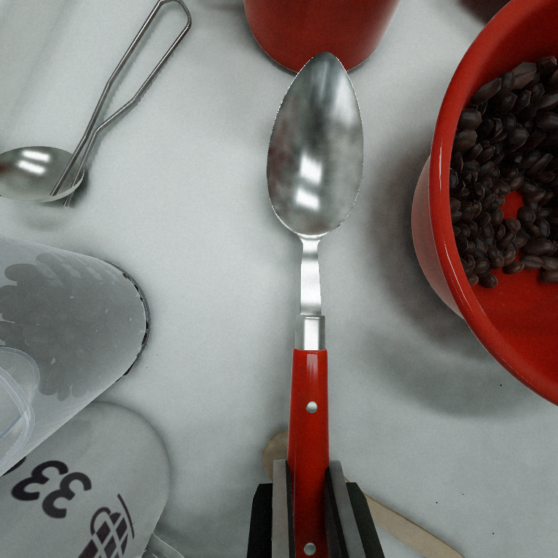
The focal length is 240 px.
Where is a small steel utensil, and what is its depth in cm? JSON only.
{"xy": [44, 168], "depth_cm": 12.2}
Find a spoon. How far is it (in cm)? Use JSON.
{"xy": [316, 161], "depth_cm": 10.2}
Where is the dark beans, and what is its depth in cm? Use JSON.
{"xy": [500, 230], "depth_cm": 12.4}
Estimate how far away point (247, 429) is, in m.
0.127
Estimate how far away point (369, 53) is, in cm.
12.4
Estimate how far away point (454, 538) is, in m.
0.132
